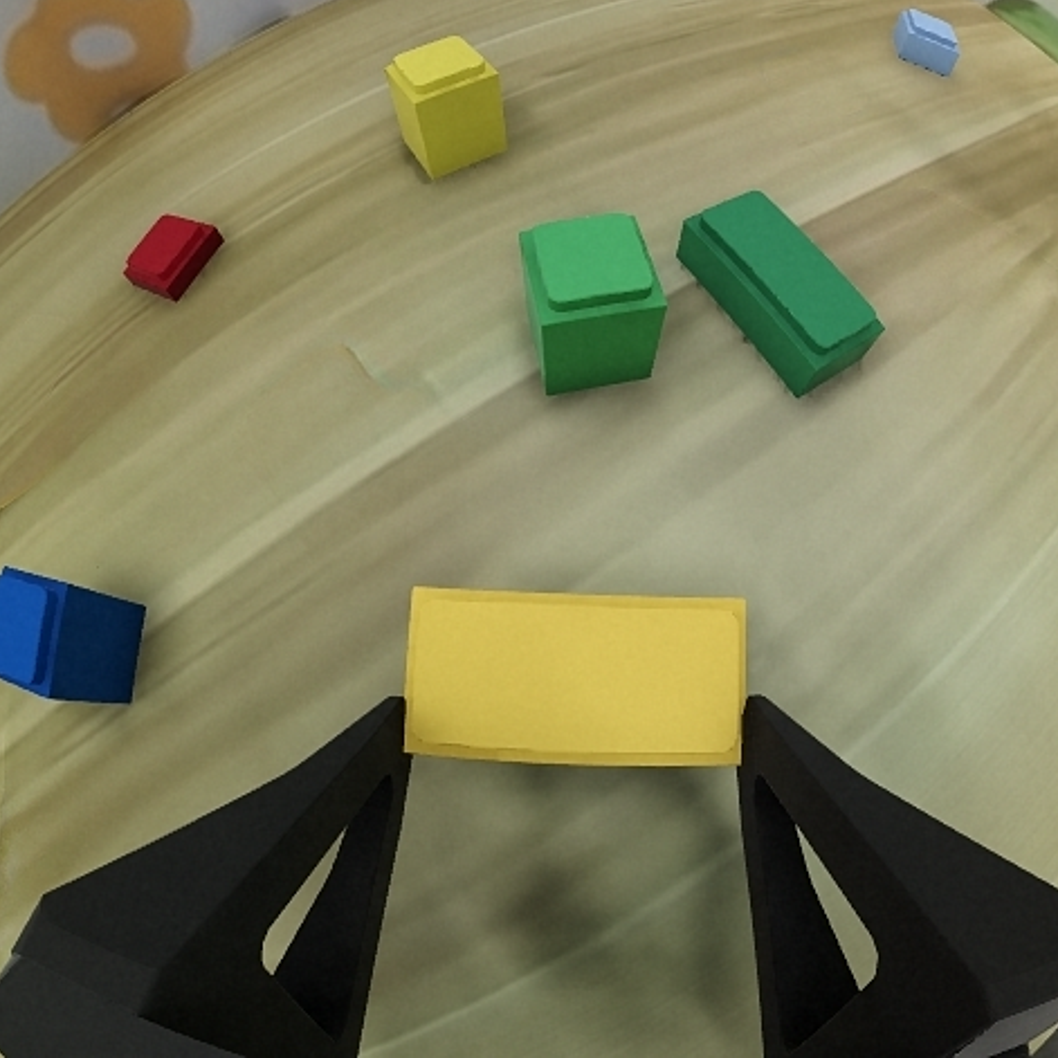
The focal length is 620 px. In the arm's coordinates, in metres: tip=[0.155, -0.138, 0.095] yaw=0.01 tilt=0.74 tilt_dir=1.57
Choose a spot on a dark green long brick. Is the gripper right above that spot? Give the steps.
Dark green long brick: pixel (753, 245)
Spot straight below the gripper: (572, 715)
Error right in the image ≈ 0.051 m
Error up in the image ≈ 0.133 m
Image right, in the arm's axes = (cos(yaw), sin(yaw)) = (cos(0.01), sin(0.01)) = (1.000, 0.010)
Image up, in the arm's axes = (-sin(yaw), cos(yaw)) = (-0.010, 1.000)
Move = error right × image right + error up × image up = 0.051 × (1.000, 0.010) + 0.133 × (-0.010, 1.000) = (0.050, 0.134) m
Goal = tip + move = (0.155, -0.138) + (0.050, 0.134) = (0.205, -0.004) m
Length of the move = √(0.050² + 0.134²) = 0.143 m
Lined up (within 0.02 m)? 0.143 ≥ 0.02, so no
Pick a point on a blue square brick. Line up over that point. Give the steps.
Blue square brick: pixel (93, 659)
Spot straight below the gripper: (572, 715)
Error right in the image ≈ -0.134 m
Error up in the image ≈ 0.002 m
Image right, in the arm's axes = (cos(yaw), sin(yaw)) = (cos(0.01), sin(0.01)) = (1.000, 0.010)
Image up, in the arm's axes = (-sin(yaw), cos(yaw)) = (-0.010, 1.000)
Move = error right × image right + error up × image up = -0.134 × (1.000, 0.010) + 0.002 × (-0.010, 1.000) = (-0.134, 0.001) m
Goal = tip + move = (0.155, -0.138) + (-0.134, 0.001) = (0.021, -0.137) m
Length of the move = √((-0.134)² + 0.001²) = 0.134 m
Lined up before the move (within 0.02 m)? 0.134 ≥ 0.02, so no
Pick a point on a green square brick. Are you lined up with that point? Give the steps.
Green square brick: pixel (596, 329)
Spot straight below the gripper: (572, 715)
Error right in the image ≈ 0.003 m
Error up in the image ≈ 0.093 m
Image right, in the arm's axes = (cos(yaw), sin(yaw)) = (cos(0.01), sin(0.01)) = (1.000, 0.010)
Image up, in the arm's axes = (-sin(yaw), cos(yaw)) = (-0.010, 1.000)
Move = error right × image right + error up × image up = 0.003 × (1.000, 0.010) + 0.093 × (-0.010, 1.000) = (0.002, 0.093) m
Goal = tip + move = (0.155, -0.138) + (0.002, 0.093) = (0.157, -0.045) m
Length of the move = √(0.002² + 0.093²) = 0.093 m
Lined up (within 0.02 m)? 0.093 ≥ 0.02, so no
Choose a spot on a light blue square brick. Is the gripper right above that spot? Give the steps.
Light blue square brick: pixel (942, 52)
Spot straight below the gripper: (572, 715)
Error right in the image ≈ 0.195 m
Error up in the image ≈ 0.317 m
Image right, in the arm's axes = (cos(yaw), sin(yaw)) = (cos(0.01), sin(0.01)) = (1.000, 0.010)
Image up, in the arm's axes = (-sin(yaw), cos(yaw)) = (-0.010, 1.000)
Move = error right × image right + error up × image up = 0.195 × (1.000, 0.010) + 0.317 × (-0.010, 1.000) = (0.192, 0.319) m
Goal = tip + move = (0.155, -0.138) + (0.192, 0.319) = (0.347, 0.181) m
Length of the move = √(0.192² + 0.319²) = 0.372 m
Lined up (within 0.02 m)? 0.372 ≥ 0.02, so no
